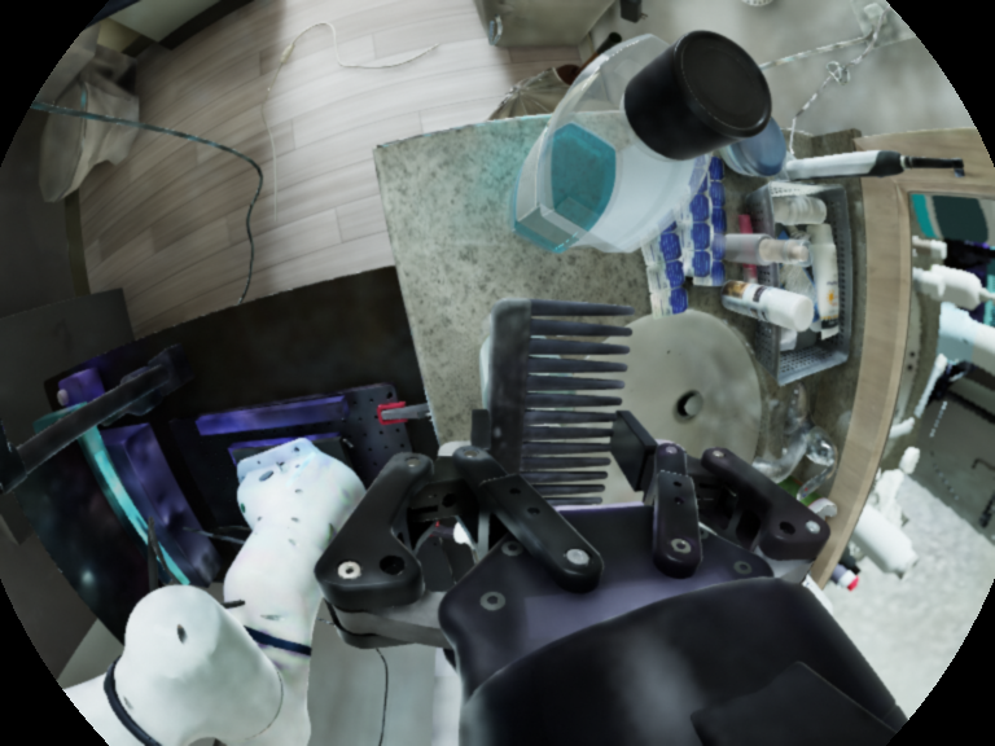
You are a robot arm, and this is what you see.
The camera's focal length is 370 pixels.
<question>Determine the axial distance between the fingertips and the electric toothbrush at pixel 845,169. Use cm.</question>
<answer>10.1 centimetres</answer>
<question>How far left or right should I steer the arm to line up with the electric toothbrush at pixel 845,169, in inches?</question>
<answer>right: 13.1 inches</answer>
